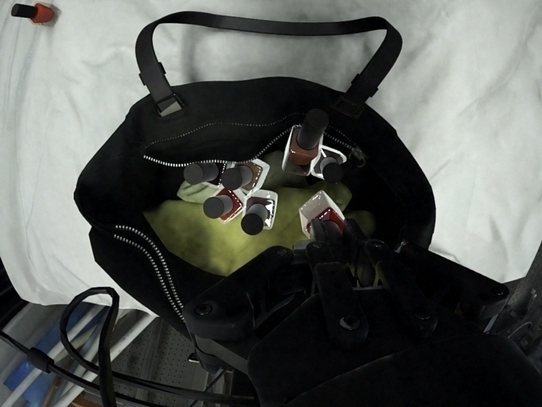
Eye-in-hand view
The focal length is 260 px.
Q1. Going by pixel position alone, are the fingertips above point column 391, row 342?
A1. Yes.

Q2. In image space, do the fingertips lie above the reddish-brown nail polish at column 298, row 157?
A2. No.

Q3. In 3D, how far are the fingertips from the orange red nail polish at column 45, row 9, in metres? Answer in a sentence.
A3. The orange red nail polish at column 45, row 9 lies roughly 0.416 m from the fingertips.

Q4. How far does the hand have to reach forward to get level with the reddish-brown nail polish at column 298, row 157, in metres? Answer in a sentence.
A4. The approach-axis offset between the TCP and the reddish-brown nail polish at column 298, row 157 is 0.060 m.

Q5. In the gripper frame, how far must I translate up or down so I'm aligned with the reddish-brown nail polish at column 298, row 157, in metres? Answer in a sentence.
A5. According to the wrist camera, the reddish-brown nail polish at column 298, row 157 sits relative to the claw's center line at 0.040 m up.

